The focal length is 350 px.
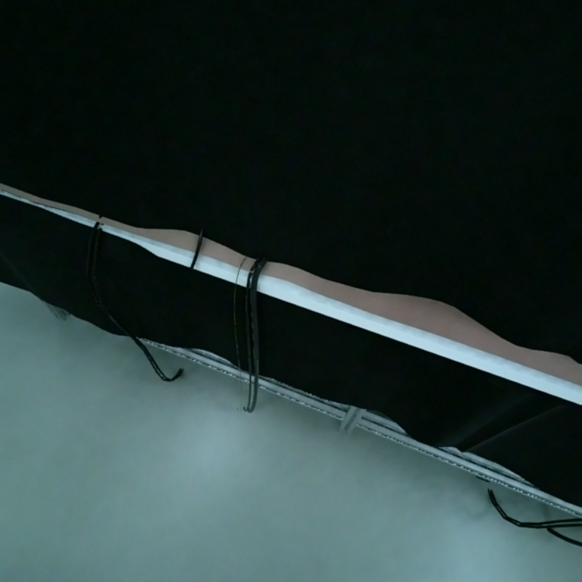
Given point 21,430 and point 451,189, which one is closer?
point 451,189

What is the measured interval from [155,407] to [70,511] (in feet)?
1.081

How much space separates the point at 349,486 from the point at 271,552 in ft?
0.898

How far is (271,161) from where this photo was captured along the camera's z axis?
0.430 metres

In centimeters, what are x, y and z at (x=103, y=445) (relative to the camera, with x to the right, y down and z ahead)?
(-56.5, 46.4, 104.7)

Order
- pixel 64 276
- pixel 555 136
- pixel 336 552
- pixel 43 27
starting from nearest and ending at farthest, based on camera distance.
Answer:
pixel 555 136 → pixel 43 27 → pixel 64 276 → pixel 336 552

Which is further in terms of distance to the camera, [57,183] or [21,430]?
[21,430]

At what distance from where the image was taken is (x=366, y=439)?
1.106 meters

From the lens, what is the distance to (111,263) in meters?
0.635

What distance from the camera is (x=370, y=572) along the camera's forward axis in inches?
35.61

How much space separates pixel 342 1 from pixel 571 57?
18.1 cm

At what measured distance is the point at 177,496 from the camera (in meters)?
0.979

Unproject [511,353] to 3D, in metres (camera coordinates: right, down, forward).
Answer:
(0.315, 0.089, 0.498)

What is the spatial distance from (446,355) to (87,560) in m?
1.018

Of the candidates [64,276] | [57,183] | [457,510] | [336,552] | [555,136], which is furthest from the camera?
[457,510]

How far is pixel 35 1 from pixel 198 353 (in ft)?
2.949

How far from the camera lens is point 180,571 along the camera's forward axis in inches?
34.67

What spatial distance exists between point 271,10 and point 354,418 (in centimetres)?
94.5

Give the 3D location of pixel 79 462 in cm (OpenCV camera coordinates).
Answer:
(-61.8, 50.1, 101.4)

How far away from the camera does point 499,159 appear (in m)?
0.335

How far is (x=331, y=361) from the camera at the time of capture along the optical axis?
26.19 inches

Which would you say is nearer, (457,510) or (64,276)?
(64,276)

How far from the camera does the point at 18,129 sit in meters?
0.514
